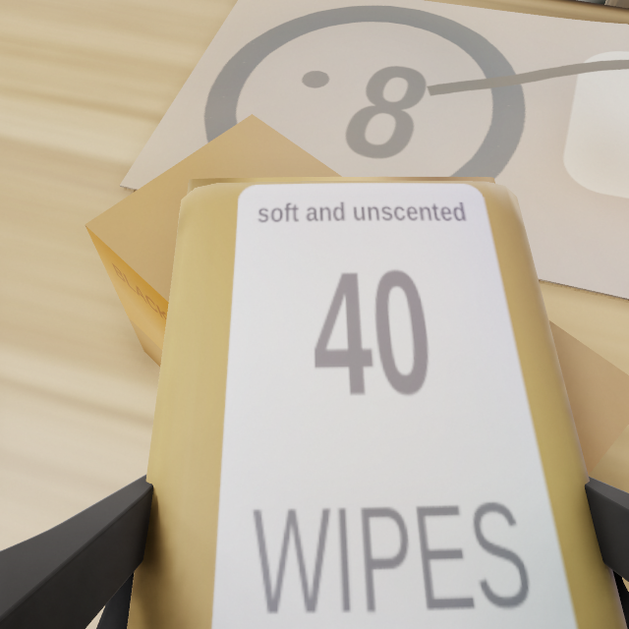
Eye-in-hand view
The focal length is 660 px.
Need depth of the spot at (x=248, y=110) from the camera. A rough figure will do. 34 centimeters
Is it the case that the spot at (x=163, y=229) lies farther from the camera than the spot at (x=305, y=571)? yes
How much more depth does the spot at (x=306, y=261) have than the spot at (x=83, y=546)? A rough figure will do. 5 centimeters
Find the distance between the spot at (x=305, y=398) and the spot at (x=248, y=110). A rough figure will do. 26 centimeters
Depth of the spot at (x=134, y=291) from the viewer? A rough figure will do. 21 centimeters
